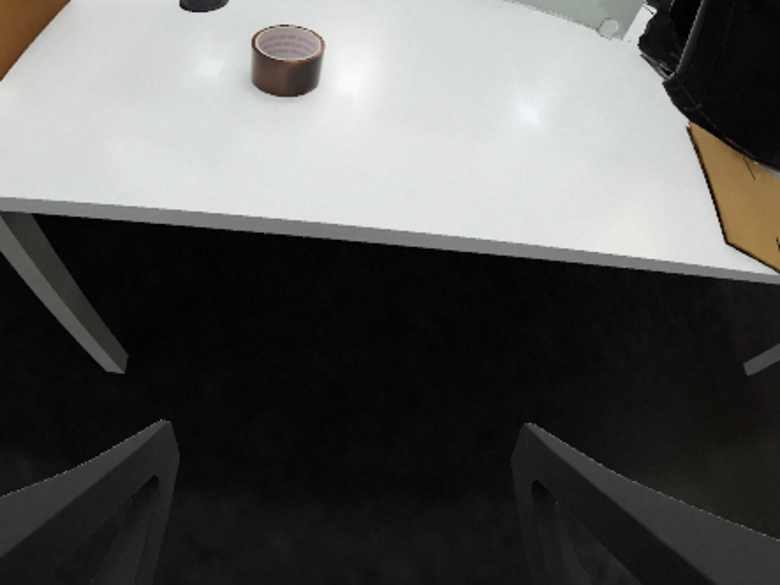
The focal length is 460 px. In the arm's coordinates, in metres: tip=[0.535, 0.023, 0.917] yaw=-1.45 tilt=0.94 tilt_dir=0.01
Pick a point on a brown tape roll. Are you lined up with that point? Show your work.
Brown tape roll: at (293, 71)
Going straight down, the gripper lands at: (277, 504)
Error right in the image ≈ -0.039 m (measured parallel to the ground, though from here the point appears right of the landing spot)
Error up in the image ≈ 0.405 m
Image right, in the arm's axes = (cos(yaw), sin(yaw)) = (cos(-1.45), sin(-1.45)) = (0.121, -0.993)
Image up, in the arm's axes = (-sin(yaw), cos(yaw)) = (0.993, 0.121)
Move = error right * image right + error up * image up = -0.039 * (0.121, -0.993) + 0.405 * (0.993, 0.121) = (0.397, 0.088) m
Goal = tip + move = (0.535, 0.023) + (0.397, 0.088) = (0.932, 0.111) m
Length of the move = sqrt(0.397^2 + 0.088^2) = 0.407 m
Lined up (within 0.02 m)? 0.407 >= 0.02, so no
